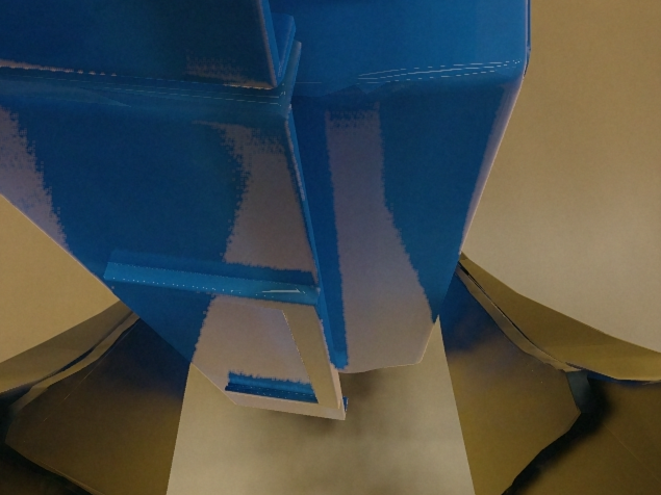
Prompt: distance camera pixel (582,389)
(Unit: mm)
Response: About 66 mm from the camera.

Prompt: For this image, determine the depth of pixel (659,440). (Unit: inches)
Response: Maybe 2.1 in.

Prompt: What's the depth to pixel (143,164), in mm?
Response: 53 mm or so.

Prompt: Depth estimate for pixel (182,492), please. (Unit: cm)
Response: Pixel (182,492) sits about 18.7 cm away.

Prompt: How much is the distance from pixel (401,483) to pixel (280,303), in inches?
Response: Just about 5.3 in.

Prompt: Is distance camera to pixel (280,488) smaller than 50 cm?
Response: Yep

